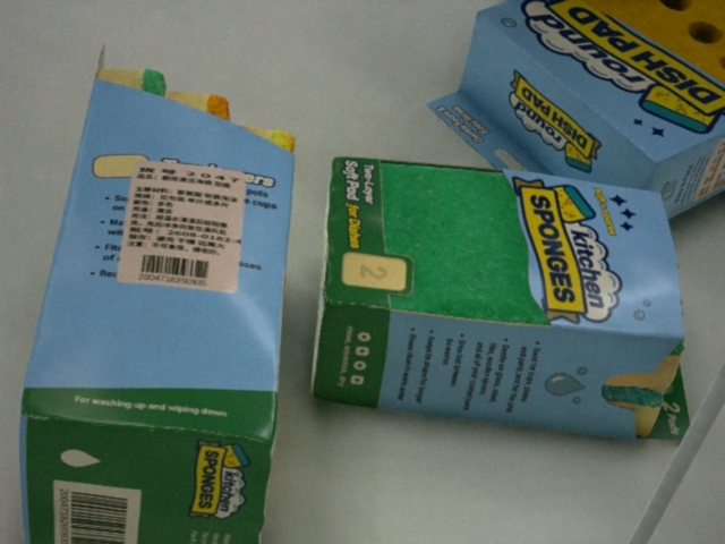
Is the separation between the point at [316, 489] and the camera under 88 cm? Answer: yes
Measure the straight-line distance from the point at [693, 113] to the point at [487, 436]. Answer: roughly 16.0 cm
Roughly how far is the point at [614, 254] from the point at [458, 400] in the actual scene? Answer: roughly 7.0 cm
